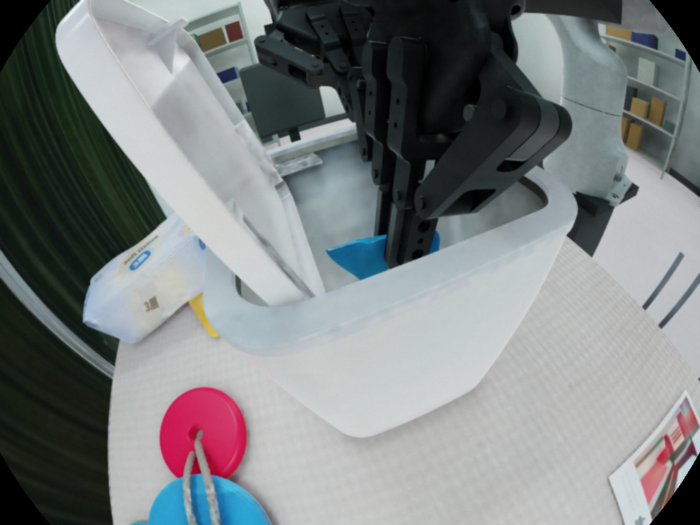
For this photo, is the point at 353,32 or the white bin at 215,160 closer to the camera?
Answer:
The white bin at 215,160
What depth does the camera see the colourful discs at 212,495 at?
Answer:
About 12.0 cm
What distance is the point at 460,372 from the camera at?
Answer:
About 12.6 cm
How far away from the viewer does the point at 321,377 sit?
Answer:
About 7.6 cm
What's the distance to the point at 241,523 from the camera position?
Answer:
About 11.5 cm
